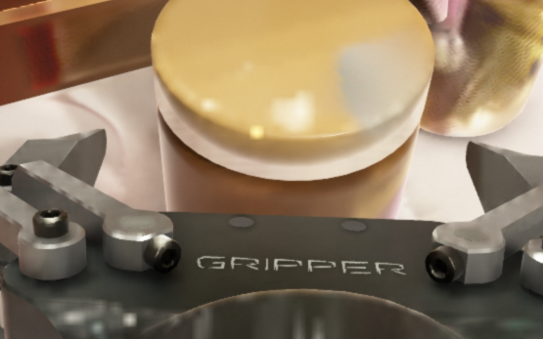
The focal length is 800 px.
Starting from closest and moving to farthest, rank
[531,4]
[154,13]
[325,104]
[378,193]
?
[325,104] → [378,193] → [531,4] → [154,13]

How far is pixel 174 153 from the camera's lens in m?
0.22

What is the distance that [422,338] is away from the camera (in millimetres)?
92

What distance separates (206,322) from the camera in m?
0.09

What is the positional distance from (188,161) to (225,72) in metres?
0.03

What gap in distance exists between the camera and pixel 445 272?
0.12m

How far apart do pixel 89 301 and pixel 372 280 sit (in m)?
0.04

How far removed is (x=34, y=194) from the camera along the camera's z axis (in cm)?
14.5

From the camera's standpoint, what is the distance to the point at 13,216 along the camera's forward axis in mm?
126

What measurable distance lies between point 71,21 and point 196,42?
95 millimetres

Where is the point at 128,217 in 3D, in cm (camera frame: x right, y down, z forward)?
(-2.3, 0.8, 12.7)

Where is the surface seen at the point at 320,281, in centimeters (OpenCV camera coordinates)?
(0.7, 1.7, 12.3)

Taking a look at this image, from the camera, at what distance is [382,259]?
0.13m

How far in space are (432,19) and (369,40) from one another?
38 mm

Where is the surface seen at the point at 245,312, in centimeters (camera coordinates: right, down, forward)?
(-0.3, 1.6, 9.2)

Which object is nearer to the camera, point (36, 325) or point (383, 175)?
point (36, 325)

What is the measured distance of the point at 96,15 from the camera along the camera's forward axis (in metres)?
0.29

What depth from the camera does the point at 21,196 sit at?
149 millimetres

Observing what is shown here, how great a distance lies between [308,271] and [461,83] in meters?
0.16

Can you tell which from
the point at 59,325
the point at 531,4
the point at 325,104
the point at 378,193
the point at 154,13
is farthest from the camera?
the point at 154,13

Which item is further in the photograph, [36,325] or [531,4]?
[531,4]

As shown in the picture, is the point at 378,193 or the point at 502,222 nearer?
the point at 502,222

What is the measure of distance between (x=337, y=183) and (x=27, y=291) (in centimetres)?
10.4
